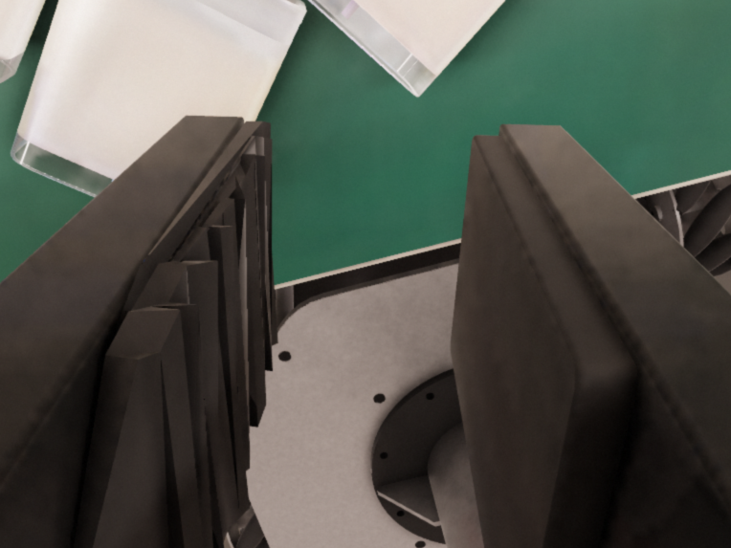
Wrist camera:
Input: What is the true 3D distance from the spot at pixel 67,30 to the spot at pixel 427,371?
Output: Going straight from the spot at pixel 67,30 to the spot at pixel 427,371 covers 62.2 cm.
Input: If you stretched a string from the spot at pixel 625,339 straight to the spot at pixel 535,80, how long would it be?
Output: From the spot at pixel 625,339 to the spot at pixel 535,80 it is 13.1 cm.
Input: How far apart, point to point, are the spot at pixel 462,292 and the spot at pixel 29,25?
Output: The real-world distance between the spot at pixel 462,292 and the spot at pixel 29,25 is approximately 10.4 cm.
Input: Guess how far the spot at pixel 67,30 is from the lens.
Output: The distance between the lens and the spot at pixel 67,30 is 12.8 cm.
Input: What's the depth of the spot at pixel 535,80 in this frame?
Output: The photo places the spot at pixel 535,80 at a depth of 15.9 cm.
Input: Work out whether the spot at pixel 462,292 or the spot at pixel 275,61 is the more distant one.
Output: Ranking the spot at pixel 462,292 and the spot at pixel 275,61 by depth, the farther comes out as the spot at pixel 275,61.
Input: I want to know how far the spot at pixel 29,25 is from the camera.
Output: The depth of the spot at pixel 29,25 is 13.4 cm.
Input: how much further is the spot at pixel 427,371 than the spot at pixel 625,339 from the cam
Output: The difference in camera distance, the spot at pixel 427,371 minus the spot at pixel 625,339, is 68.4 cm.
